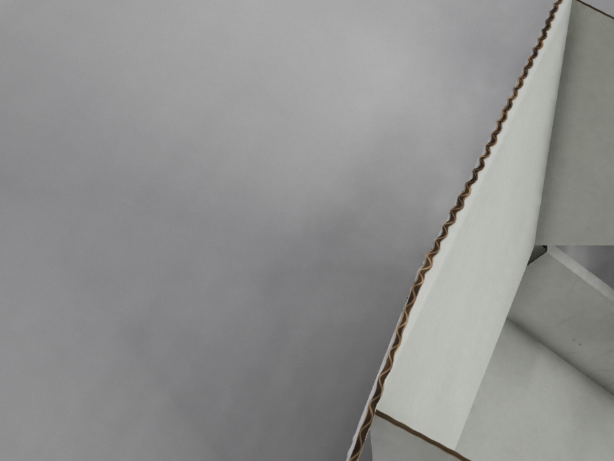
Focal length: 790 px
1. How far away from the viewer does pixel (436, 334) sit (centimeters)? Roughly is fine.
~16 centimeters.
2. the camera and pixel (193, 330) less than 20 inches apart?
Yes.
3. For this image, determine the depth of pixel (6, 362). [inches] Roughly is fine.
~9 inches.
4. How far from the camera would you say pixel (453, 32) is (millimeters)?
~388 millimeters.
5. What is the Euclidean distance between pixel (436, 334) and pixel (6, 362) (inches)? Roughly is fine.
~5 inches.
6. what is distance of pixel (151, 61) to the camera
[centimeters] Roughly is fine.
~30 centimeters.
